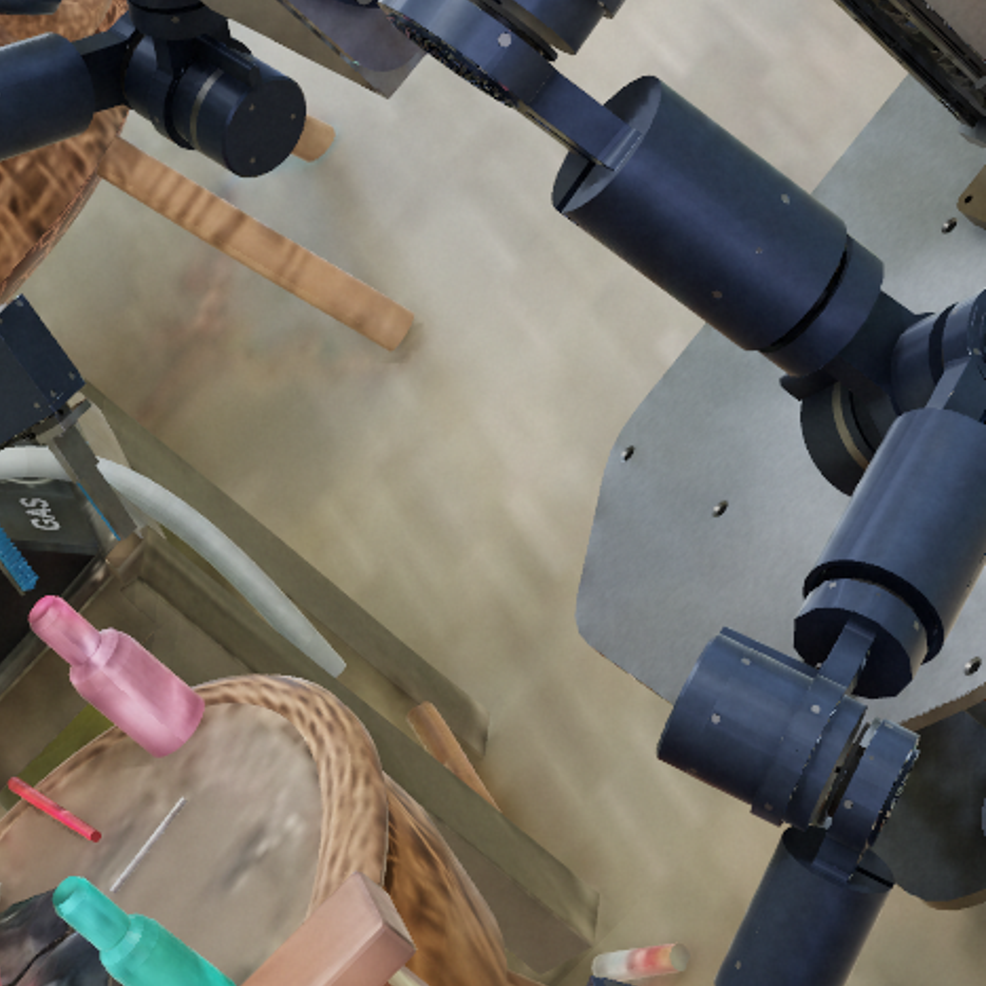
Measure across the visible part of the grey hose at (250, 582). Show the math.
True size ≈ 22.7 cm
Opposite edges: (114, 462), (345, 666)
Size in pixels = √((345 − 114)² + (666 − 462)²) = 308 px
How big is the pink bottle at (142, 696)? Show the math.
True size ≈ 11.1 cm
Opposite edges: (66, 633), (190, 736)
Size in pixels = √((190 − 66)² + (736 − 633)²) = 161 px
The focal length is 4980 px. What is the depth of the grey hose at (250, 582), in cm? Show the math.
Distance from the camera = focal length × true size / size in pixels = 4980 × 22.7 / 308 = 367.0 cm
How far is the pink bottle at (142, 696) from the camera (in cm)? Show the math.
Distance from the camera = focal length × true size / size in pixels = 4980 × 11.1 / 161 = 343.3 cm
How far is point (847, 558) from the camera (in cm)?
235.3
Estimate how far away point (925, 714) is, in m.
2.816
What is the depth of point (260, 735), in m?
3.244
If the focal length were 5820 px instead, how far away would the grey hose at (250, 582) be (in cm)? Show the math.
Distance from the camera = focal length × true size / size in pixels = 5820 × 22.7 / 308 = 428.9 cm
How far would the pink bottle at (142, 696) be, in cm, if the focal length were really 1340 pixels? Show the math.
Distance from the camera = focal length × true size / size in pixels = 1340 × 11.1 / 161 = 92.4 cm
